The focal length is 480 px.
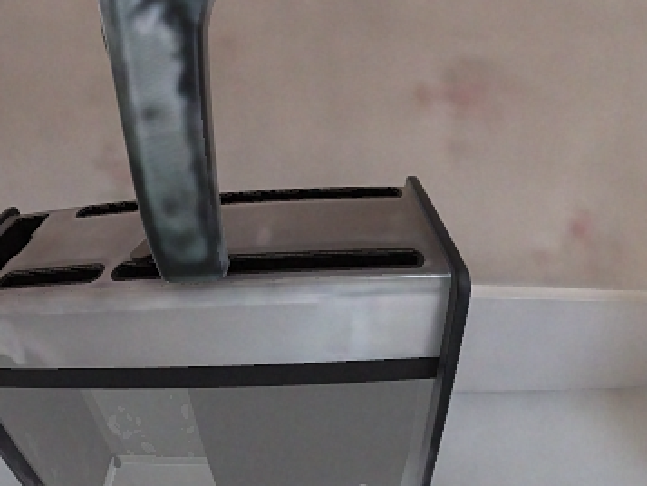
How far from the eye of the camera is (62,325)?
0.150 meters

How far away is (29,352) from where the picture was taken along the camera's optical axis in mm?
155

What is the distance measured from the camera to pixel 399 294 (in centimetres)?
14.9

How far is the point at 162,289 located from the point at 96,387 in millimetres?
57

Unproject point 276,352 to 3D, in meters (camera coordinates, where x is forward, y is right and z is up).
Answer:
(0.158, -0.016, -0.037)

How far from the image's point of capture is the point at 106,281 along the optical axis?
0.482 feet

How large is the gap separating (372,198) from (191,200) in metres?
0.086

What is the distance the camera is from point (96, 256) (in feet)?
0.531

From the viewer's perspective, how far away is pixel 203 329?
0.152m

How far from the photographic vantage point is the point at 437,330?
0.513 feet

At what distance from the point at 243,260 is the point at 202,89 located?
60 mm

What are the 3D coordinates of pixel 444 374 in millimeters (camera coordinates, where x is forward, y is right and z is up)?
(156, 42, -44)

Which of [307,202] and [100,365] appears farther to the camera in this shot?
[307,202]

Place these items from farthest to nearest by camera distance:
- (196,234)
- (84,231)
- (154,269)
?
(84,231), (154,269), (196,234)

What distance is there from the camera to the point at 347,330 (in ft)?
0.508

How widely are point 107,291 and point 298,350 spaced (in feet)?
0.220

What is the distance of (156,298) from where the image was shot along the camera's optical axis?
0.146 meters

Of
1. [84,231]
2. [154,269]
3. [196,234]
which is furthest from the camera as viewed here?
[84,231]

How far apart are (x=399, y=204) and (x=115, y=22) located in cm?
12.5

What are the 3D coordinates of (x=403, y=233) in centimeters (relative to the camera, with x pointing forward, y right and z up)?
(16.9, 2.8, 0.4)

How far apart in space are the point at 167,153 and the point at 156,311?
5.4 centimetres

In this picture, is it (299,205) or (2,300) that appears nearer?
(2,300)
